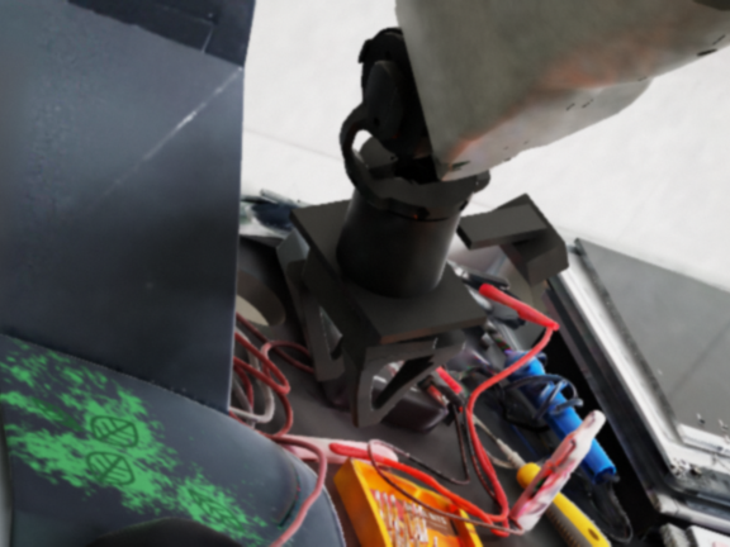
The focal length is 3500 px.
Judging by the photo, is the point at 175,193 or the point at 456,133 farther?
the point at 175,193

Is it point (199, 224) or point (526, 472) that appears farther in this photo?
point (526, 472)

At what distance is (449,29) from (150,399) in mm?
278

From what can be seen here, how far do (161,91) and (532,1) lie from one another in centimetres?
37.1

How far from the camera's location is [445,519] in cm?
194.9

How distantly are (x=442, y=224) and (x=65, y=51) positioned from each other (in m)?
0.221

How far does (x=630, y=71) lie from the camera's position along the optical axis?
5.068 ft

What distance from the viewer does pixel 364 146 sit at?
1802mm

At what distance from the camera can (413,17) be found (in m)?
1.682

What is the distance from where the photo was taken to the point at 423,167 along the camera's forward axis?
5.942 feet

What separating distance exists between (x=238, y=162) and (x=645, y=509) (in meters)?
0.358

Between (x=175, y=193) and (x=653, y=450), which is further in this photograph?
(x=653, y=450)

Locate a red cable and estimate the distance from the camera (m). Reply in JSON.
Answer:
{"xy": [271, 346], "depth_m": 1.987}

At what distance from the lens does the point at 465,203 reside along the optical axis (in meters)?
1.795

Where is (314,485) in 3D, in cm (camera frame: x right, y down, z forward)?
(-2.6, 11.1, 182.8)

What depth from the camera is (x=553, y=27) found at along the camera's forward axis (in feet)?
5.054

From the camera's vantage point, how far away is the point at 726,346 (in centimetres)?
222.0

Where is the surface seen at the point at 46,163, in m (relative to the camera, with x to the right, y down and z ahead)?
(-0.165, -0.057, 1.809)
